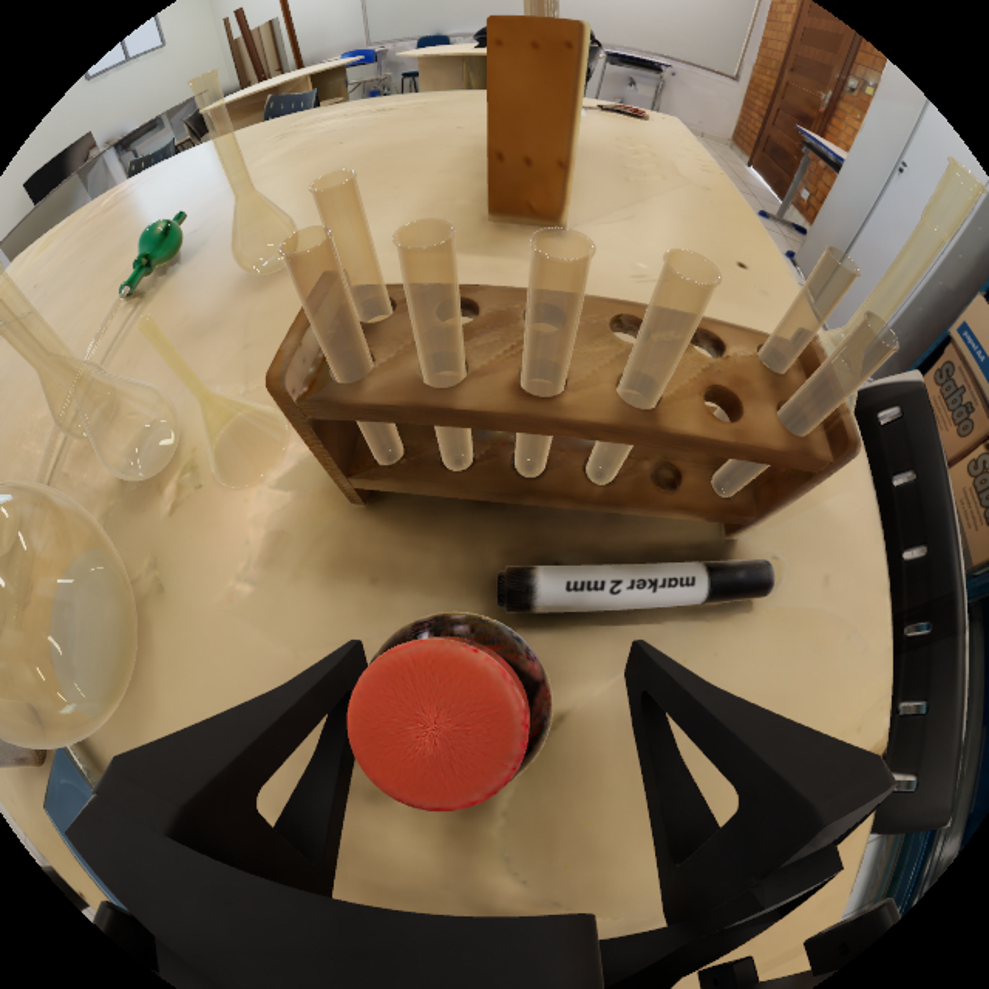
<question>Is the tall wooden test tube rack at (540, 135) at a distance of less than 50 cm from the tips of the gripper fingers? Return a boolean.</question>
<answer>true</answer>
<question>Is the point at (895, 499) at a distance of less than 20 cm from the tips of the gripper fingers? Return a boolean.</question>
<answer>false</answer>
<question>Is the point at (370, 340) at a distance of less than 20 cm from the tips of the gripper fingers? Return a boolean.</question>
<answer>true</answer>
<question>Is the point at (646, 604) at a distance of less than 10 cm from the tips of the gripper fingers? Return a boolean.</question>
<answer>true</answer>
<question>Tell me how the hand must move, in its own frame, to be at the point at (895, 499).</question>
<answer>right: 37.9 cm / down: 1.4 cm / forward: 14.9 cm</answer>
